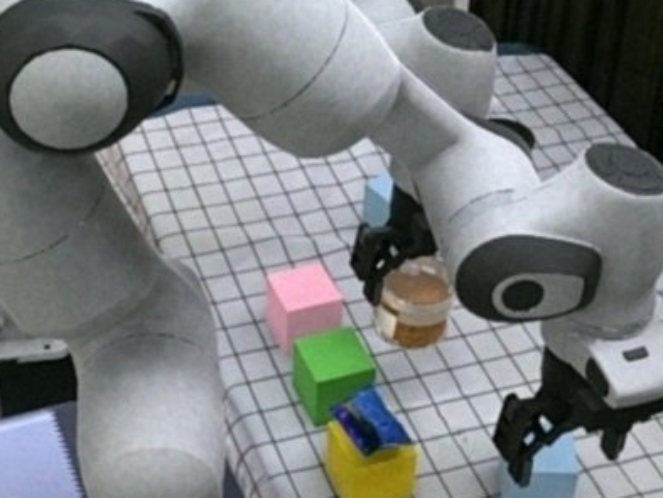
The distance between the lens and the blue packet at column 368, row 412 is 1.43 m.
Out of the pink cube at column 292, row 314 and the spot at pixel column 147, row 152, the one further from the camera is the spot at pixel column 147, row 152.
Given the spot at pixel column 299, row 483 and the spot at pixel column 177, row 404, the farther one from the lens is the spot at pixel column 299, row 483.
The 3D distance between the pink cube at column 292, row 314 and the spot at pixel column 91, row 120 comes to 0.80 m.
